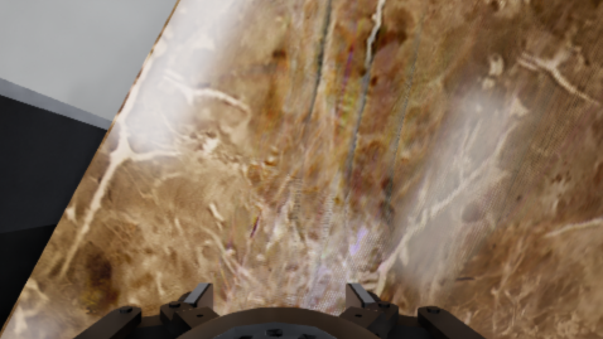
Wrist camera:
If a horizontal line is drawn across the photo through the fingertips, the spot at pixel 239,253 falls above it.
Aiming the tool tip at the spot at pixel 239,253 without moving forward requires 3 centimeters left and 1 centimeter up.
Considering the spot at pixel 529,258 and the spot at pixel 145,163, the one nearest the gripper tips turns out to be the spot at pixel 145,163.
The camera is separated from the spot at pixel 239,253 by 27 centimeters.
